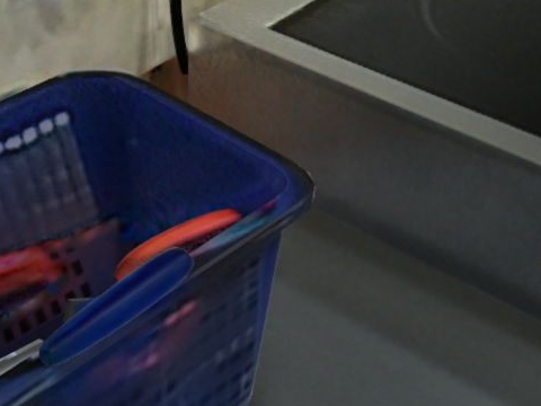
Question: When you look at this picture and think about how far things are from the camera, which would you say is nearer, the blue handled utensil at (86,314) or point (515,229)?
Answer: the blue handled utensil at (86,314)

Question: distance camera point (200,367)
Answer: 506 mm

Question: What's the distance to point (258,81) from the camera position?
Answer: 634 mm

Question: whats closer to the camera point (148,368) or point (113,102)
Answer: point (148,368)

